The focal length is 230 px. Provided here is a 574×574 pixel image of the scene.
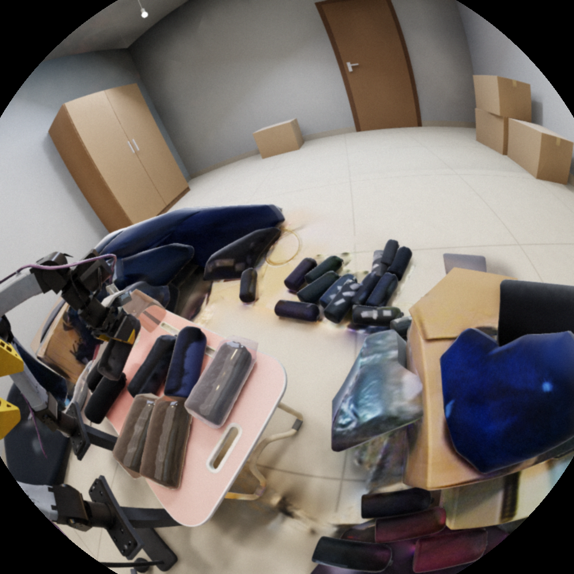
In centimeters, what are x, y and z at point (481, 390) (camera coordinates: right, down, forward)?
(28.2, 15.0, 22.4)

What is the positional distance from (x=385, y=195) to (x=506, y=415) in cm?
127.4

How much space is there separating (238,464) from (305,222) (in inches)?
45.47

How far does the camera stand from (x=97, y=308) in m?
0.375

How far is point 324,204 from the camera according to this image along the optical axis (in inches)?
51.77

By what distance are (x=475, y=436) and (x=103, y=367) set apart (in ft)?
2.259

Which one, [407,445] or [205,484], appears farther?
[407,445]

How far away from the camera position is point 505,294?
0.315m

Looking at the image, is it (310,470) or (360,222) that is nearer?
(310,470)

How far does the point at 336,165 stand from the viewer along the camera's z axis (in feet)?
5.864

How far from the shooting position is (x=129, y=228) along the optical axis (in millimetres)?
891

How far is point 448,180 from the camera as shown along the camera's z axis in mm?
1136

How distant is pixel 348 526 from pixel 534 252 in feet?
3.990

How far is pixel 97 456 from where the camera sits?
1.844ft

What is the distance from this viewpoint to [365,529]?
272mm

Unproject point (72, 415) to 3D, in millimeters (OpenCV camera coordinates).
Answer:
(-677, 406, 413)

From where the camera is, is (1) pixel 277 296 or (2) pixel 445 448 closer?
(2) pixel 445 448
